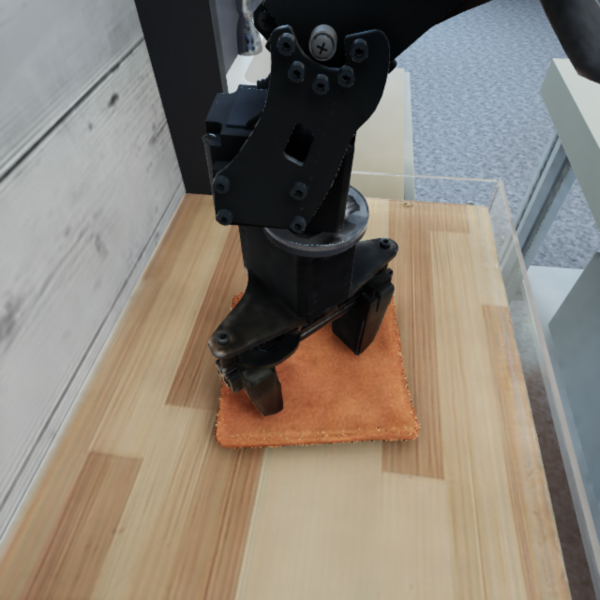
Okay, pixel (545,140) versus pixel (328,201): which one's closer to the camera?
pixel (328,201)
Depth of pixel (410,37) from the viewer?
around 98 millimetres
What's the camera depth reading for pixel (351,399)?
around 229 millimetres
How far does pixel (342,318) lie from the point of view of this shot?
around 239 millimetres
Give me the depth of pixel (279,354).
around 183 millimetres
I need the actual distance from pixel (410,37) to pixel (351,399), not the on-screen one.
around 171 millimetres
